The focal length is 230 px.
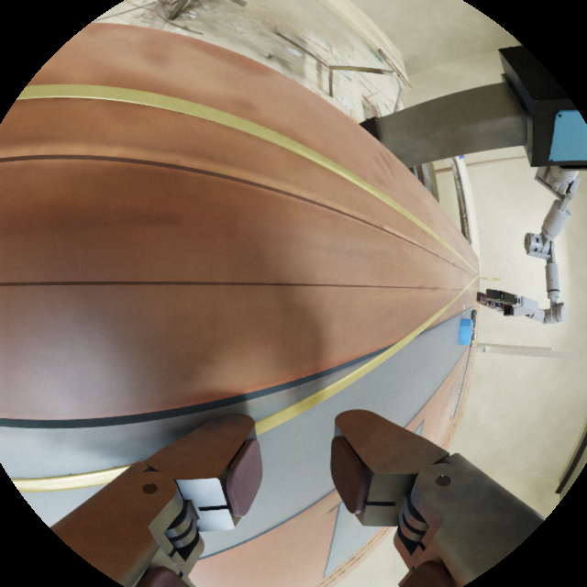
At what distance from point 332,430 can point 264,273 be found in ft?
0.426

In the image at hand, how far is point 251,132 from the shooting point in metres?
0.108

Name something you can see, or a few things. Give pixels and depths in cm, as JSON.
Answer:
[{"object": "long gold strip", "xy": [282, 418], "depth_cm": 12.4}]

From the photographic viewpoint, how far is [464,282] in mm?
529

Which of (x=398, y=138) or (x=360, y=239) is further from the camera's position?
(x=398, y=138)

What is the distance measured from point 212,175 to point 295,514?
248mm

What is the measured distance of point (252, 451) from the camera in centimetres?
7.8

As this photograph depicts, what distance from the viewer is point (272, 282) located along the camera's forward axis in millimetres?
122

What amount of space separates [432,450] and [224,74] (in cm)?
21.4

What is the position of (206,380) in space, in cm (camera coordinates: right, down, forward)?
(-4.0, 4.0, 9.8)

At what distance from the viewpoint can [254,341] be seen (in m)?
0.115

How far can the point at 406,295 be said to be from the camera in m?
0.234

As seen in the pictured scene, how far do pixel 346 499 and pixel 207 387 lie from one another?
0.259ft

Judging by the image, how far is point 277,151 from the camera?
12.2 cm

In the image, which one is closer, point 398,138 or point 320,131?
point 320,131

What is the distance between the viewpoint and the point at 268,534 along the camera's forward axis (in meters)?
0.116

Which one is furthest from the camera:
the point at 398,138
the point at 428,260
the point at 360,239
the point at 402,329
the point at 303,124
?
the point at 398,138

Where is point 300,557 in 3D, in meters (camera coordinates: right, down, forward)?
(0.008, 0.297, 0.140)
